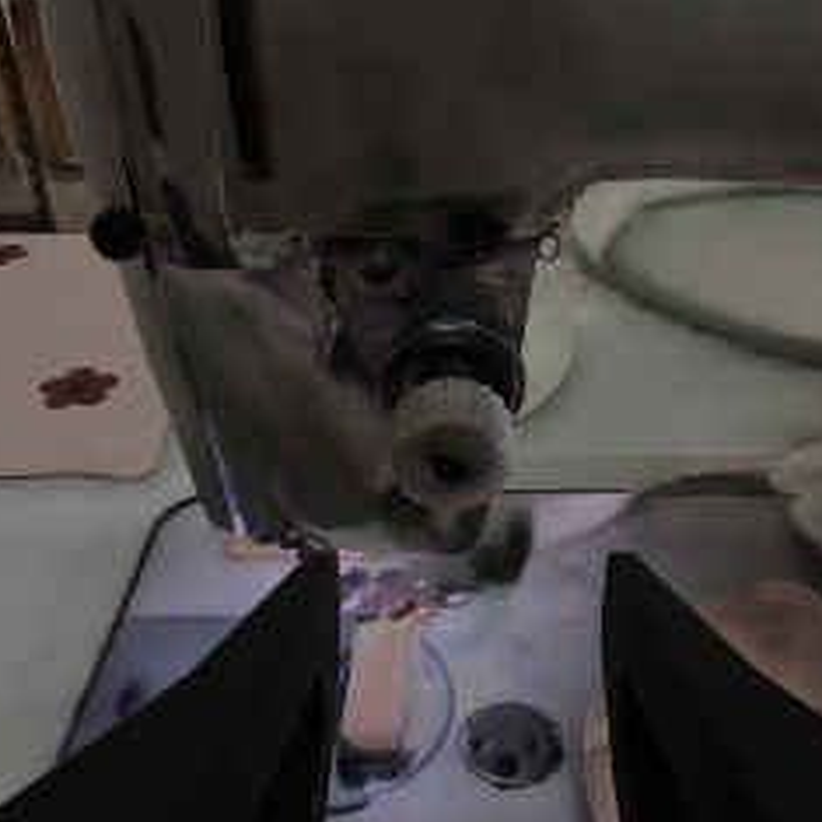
Query: What's the actual width across the sewing machine tension knob at (428, 445)?
Result: Around 18 mm across.
Query: How far off is the sewing machine tension knob at (428, 445) from whoever took this picture?
Result: Close to 134 mm.
